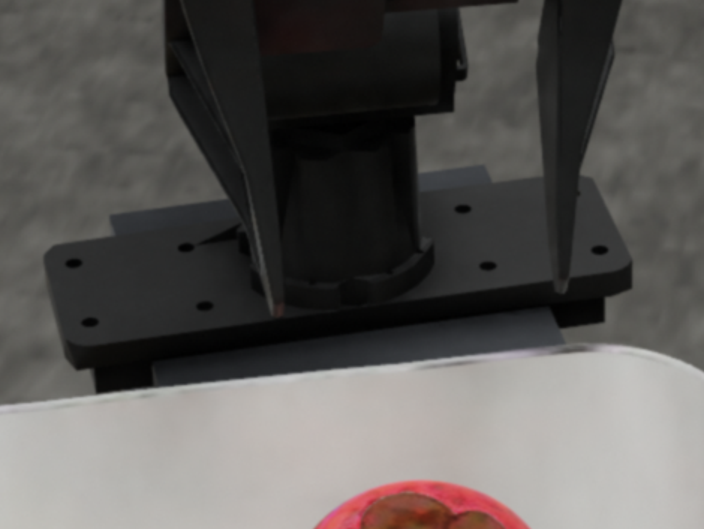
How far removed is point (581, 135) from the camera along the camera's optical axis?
1073 millimetres

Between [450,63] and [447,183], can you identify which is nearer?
[450,63]

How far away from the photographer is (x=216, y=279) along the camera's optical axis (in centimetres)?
139.8

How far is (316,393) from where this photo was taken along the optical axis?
3.896ft

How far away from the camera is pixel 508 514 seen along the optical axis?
3.714 ft

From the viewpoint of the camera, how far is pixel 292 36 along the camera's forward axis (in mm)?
1113

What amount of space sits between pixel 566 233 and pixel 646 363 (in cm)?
11.8

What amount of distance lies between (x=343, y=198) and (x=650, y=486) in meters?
0.20

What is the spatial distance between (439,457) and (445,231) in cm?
22.9

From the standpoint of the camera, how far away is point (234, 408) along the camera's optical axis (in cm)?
118.6

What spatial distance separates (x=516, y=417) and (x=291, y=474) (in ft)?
0.23

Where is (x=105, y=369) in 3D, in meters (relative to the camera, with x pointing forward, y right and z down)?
(1.376, -0.084, 0.036)

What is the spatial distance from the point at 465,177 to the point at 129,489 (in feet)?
1.05

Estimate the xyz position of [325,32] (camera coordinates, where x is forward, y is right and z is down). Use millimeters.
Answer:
(1112, -7, -64)

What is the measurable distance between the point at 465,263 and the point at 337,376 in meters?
0.22

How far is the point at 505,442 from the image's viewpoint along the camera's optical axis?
3.940ft

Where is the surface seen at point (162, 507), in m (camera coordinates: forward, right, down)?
(1.195, -0.056, 0.072)

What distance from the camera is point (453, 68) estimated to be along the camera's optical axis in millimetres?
1339

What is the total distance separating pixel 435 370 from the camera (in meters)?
1.19
